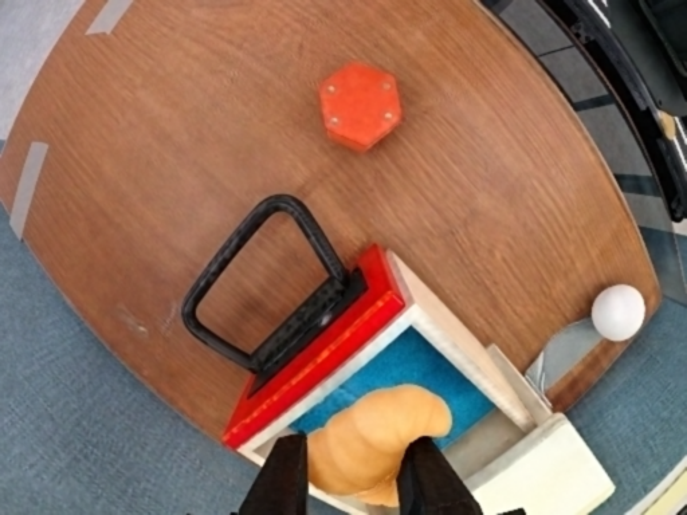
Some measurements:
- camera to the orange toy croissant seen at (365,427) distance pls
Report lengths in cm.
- around 8.5 cm
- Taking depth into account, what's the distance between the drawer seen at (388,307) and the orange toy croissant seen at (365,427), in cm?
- around 4.6 cm
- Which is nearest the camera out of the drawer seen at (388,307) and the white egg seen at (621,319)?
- the drawer
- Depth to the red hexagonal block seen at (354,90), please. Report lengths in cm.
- around 14.2 cm
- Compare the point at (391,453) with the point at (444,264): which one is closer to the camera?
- the point at (391,453)
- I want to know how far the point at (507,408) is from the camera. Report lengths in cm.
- around 12.9 cm
